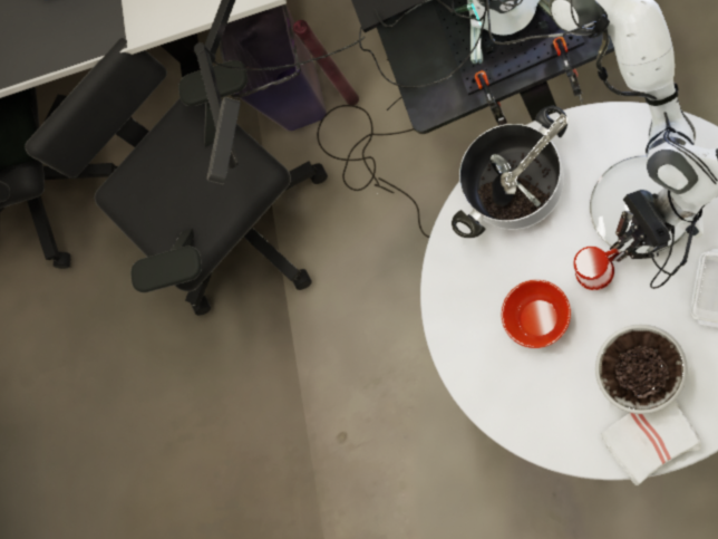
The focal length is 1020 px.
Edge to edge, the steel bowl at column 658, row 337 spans 0.20 m.
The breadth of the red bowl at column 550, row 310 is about 0.16 m.
